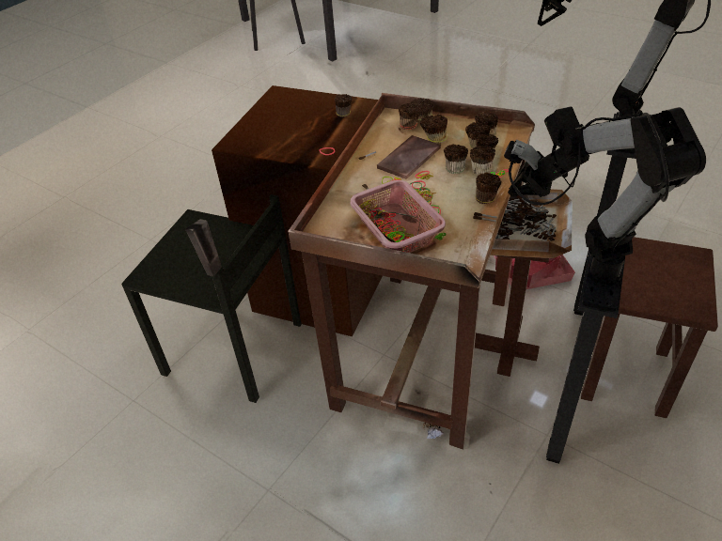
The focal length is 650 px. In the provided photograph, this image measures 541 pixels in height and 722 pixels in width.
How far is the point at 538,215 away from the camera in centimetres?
188.0

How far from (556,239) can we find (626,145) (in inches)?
23.62

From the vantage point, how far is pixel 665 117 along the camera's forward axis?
1.168 meters

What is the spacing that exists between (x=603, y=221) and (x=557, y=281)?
117.0 centimetres

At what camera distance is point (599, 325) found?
4.994 ft

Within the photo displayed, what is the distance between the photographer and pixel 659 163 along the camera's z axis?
1110 millimetres

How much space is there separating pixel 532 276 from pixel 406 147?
775 mm

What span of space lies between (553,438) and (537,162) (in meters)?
0.839

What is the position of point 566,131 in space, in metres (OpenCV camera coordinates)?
(0.444, -0.302, 1.410)

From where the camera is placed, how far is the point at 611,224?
1.319 metres

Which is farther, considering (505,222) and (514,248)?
(505,222)

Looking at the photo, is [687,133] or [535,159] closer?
[687,133]

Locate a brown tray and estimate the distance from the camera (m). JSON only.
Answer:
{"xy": [534, 248], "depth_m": 1.722}

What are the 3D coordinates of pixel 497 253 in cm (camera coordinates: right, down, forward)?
(37.0, -4.7, 176.4)

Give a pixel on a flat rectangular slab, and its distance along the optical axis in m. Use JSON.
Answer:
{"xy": [411, 162], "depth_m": 1.827}

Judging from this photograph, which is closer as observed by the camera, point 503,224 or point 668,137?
point 668,137

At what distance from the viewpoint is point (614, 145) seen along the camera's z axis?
1255mm

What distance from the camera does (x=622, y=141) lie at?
122.7 centimetres

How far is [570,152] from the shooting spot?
137.2 cm

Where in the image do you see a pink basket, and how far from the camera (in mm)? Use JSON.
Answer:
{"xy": [429, 234], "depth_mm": 1530}
